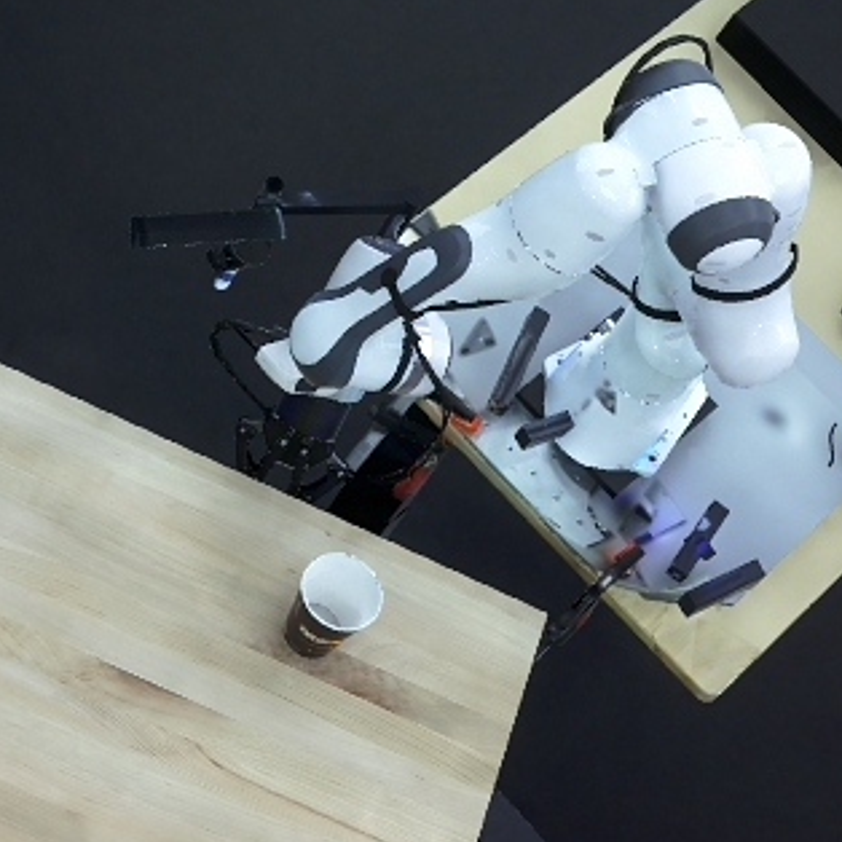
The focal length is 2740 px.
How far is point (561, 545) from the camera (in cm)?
323.5
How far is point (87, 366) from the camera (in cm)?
404.2
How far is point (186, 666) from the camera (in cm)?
288.5
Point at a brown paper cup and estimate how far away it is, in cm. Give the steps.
Pixel: (325, 620)
Edges: (284, 632), (370, 571)
Span in pixels = sqrt((370 - 284)^2 + (632 - 571)^2) = 105 px
Physical span: about 11.7 cm
Depth = focal length * physical span / span in pixels = 2740 * 11.7 / 105 = 305.3 cm
